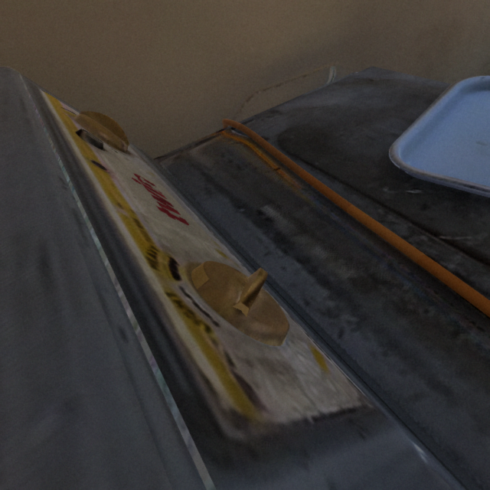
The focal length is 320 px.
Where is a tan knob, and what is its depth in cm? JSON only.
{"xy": [252, 315], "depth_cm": 12.3}
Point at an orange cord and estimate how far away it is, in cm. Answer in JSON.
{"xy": [405, 248], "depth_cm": 23.1}
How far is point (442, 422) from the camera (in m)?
0.171
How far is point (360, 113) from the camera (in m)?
0.403
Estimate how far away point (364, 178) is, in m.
0.309
